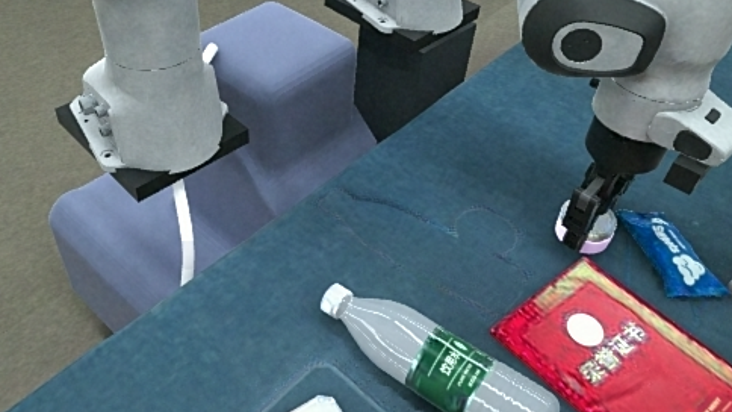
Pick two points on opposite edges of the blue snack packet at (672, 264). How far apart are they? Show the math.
Real span ≈ 12.7 cm
Endpoints: (628, 210), (699, 296)
Apparent span = √((699 - 628)² + (296 - 210)²) = 112 px
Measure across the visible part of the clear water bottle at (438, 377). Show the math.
Real span ≈ 6.2 cm
Endpoints: (425, 399), (462, 340)
Apparent span = √((462 - 425)² + (399 - 340)²) = 70 px
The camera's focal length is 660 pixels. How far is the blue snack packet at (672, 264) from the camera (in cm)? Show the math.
Distance = focal length · real span / apparent span = 660 · 12.7 / 112 = 74.8 cm
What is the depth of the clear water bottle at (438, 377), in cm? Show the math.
Distance = focal length · real span / apparent span = 660 · 6.2 / 70 = 58.5 cm
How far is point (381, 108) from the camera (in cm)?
118.8
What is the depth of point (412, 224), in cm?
77.6
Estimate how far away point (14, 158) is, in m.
1.900
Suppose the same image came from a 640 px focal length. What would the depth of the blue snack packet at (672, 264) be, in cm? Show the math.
Distance = focal length · real span / apparent span = 640 · 12.7 / 112 = 72.6 cm
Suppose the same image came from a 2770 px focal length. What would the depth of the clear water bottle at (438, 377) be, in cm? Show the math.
Distance = focal length · real span / apparent span = 2770 · 6.2 / 70 = 245.3 cm
